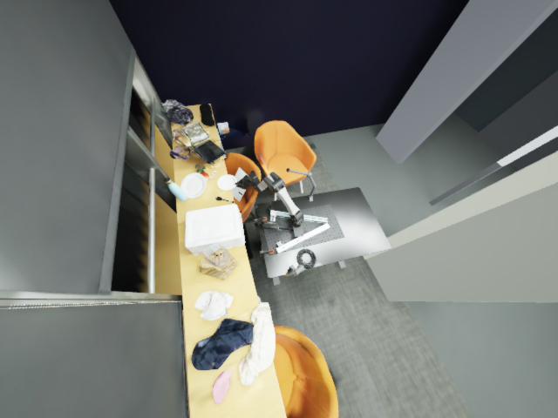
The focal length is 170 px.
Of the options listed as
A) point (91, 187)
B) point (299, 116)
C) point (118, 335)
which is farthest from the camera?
point (299, 116)

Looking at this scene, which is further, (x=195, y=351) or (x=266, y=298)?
(x=266, y=298)

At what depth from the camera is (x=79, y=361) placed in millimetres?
489

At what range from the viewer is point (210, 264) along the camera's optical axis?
104.9cm

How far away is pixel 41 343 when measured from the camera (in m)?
0.419

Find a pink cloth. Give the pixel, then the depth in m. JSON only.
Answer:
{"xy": [218, 393], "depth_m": 0.892}

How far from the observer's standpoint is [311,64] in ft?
6.780

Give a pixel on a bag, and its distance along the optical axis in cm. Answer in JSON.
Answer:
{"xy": [220, 270], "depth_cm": 107.8}

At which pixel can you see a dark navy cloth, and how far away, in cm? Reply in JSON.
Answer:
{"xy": [223, 343], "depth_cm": 96.6}

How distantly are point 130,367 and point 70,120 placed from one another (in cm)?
97.9

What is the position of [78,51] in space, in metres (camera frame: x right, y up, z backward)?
(-0.944, 0.743, -0.804)

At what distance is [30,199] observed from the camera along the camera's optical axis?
1.541 feet

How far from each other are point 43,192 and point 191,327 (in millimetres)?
941

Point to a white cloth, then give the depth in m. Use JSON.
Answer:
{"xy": [212, 306], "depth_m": 1.037}

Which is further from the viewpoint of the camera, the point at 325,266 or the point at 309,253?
the point at 325,266

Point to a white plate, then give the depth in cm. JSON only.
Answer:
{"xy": [230, 183], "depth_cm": 154.1}

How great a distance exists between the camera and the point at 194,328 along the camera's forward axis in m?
1.025

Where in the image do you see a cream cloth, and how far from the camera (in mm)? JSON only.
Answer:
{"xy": [262, 320], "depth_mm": 1042}

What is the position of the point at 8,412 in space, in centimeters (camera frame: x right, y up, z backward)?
(-54.7, -41.1, -34.4)

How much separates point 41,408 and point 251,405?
858mm

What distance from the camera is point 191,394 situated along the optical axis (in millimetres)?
893

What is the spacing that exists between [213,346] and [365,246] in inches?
47.67

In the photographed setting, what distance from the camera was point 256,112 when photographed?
7.766 ft
